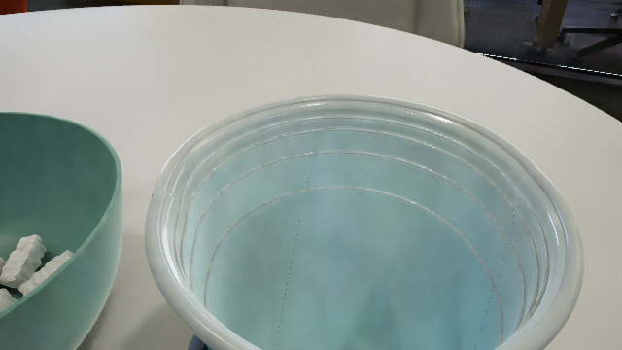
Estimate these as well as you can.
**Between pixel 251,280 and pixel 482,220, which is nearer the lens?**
pixel 482,220

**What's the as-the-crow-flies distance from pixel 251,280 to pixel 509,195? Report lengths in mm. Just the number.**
83

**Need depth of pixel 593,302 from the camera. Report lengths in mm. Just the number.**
234

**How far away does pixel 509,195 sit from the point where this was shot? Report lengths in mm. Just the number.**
119

